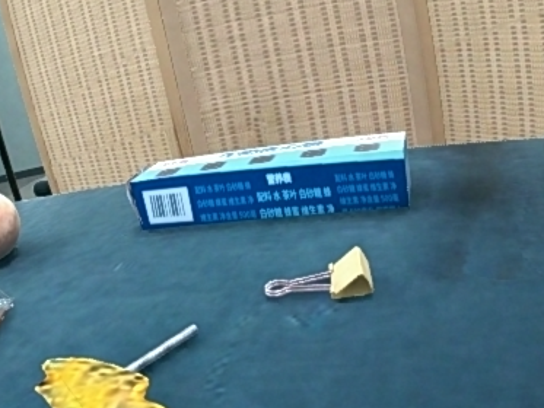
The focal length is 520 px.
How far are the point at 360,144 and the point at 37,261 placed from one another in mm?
274

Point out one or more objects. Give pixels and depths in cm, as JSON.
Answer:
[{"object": "blue cookie box", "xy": [368, 168], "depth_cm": 35.4}, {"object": "yellow binder clip", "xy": [355, 267], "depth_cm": 26.4}]

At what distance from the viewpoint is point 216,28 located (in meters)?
1.101

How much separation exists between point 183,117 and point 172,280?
0.899m

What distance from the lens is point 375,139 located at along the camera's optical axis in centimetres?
38.2

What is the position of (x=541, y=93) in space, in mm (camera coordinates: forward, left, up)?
(927, -530, 227)

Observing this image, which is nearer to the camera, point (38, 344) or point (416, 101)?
point (38, 344)

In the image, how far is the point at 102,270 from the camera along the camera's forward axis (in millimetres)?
355

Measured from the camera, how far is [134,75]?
118.0 centimetres

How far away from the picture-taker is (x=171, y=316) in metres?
0.276

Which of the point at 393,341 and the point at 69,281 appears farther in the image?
the point at 69,281

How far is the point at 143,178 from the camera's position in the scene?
1.322 ft

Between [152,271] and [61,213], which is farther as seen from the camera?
[61,213]

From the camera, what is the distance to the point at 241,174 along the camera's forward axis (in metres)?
0.377

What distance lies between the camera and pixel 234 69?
113.0 cm

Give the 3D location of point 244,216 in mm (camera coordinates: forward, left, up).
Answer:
(389, 21, -9)

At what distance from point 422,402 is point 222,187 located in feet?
0.791

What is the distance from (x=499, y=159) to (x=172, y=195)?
275mm
